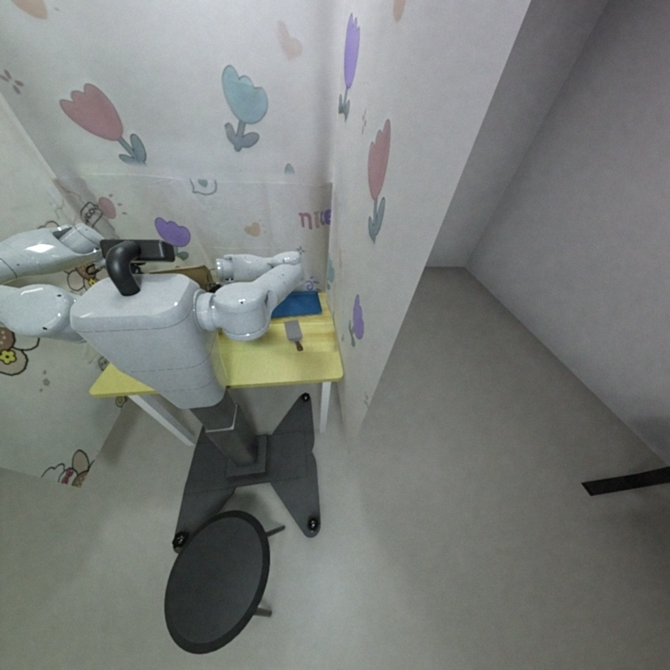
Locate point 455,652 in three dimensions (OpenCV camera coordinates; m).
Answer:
(0.509, 1.336, 0.934)

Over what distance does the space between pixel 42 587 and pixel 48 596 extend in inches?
2.01

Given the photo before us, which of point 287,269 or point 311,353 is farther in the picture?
point 311,353

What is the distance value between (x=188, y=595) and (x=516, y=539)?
1.560 metres

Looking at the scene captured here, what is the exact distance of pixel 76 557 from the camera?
3.405 ft

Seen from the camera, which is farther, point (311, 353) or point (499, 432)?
point (499, 432)

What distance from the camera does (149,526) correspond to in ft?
3.708

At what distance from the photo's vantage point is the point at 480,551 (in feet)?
3.801

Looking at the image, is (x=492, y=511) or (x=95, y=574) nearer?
(x=95, y=574)

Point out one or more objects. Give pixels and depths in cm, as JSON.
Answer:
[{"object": "stool", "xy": [216, 598], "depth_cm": 69.2}]

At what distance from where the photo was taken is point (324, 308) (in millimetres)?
1279

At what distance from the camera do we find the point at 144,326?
1.427 feet

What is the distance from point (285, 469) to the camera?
1.296 meters

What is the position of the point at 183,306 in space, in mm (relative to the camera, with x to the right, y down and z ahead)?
(-320, -60, 468)

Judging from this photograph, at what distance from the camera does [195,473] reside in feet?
4.105

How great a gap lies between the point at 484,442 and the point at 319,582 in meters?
1.296

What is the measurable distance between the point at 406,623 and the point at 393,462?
63.8 centimetres

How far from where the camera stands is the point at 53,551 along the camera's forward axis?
3.434ft
